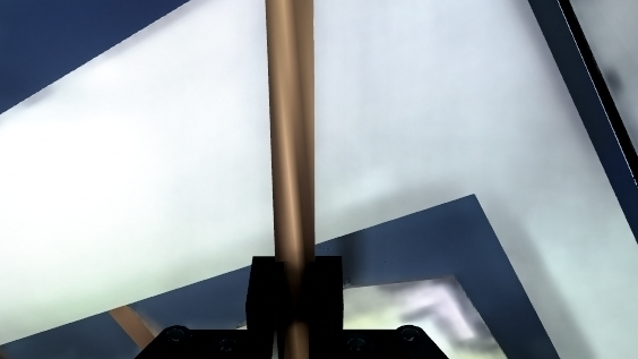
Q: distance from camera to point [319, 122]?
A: Approximately 19.5 centimeters
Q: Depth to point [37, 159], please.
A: Approximately 21.5 centimeters
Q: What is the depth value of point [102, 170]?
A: Approximately 21.4 centimeters
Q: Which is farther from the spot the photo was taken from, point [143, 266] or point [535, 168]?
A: Point [143, 266]
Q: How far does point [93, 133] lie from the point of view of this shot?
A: Approximately 20.7 centimeters
